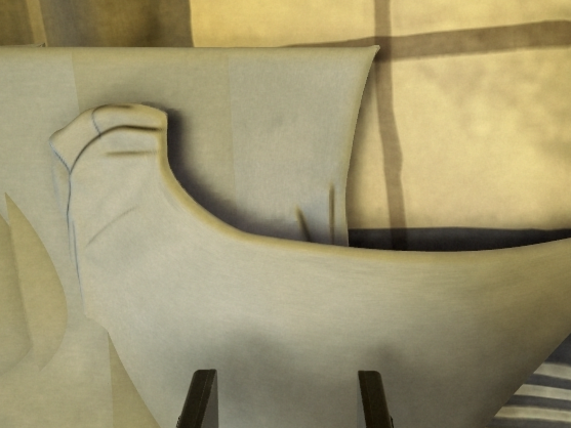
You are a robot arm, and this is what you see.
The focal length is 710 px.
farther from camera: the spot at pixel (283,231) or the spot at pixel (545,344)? The spot at pixel (283,231) sits farther back.
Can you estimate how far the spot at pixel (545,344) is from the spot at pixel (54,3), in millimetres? Just about 220 millimetres.
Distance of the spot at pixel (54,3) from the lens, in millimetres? Depth: 279 millimetres.
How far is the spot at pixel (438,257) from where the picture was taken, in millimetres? Around 214 millimetres.
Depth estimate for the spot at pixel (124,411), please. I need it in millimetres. Somewhere near 288 millimetres.
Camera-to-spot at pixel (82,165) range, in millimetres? That's 251 millimetres.
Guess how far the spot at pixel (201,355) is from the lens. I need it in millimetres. Estimated at 262 millimetres.
